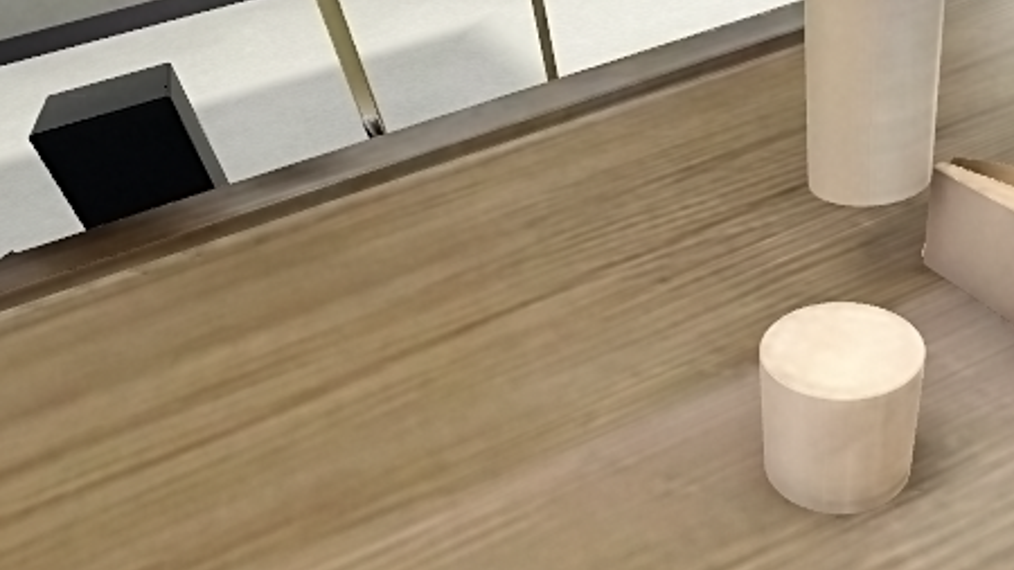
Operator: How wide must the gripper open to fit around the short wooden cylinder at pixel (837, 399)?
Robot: That'd be about 2.8 centimeters.
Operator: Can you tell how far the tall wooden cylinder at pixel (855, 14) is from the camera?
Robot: Looks like 17.3 centimeters.
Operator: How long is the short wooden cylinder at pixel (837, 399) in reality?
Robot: I'd say 4.0 centimeters.
